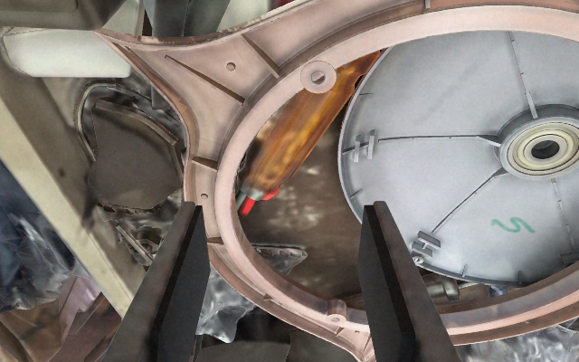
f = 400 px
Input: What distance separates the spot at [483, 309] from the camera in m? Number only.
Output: 0.251
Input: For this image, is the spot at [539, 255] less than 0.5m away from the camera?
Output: Yes.
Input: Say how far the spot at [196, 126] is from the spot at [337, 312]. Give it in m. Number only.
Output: 0.150
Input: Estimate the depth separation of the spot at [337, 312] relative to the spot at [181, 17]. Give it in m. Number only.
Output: 0.094
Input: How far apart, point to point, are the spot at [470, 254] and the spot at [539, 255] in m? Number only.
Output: 0.040
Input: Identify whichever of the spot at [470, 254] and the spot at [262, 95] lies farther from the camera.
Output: spot at [470, 254]
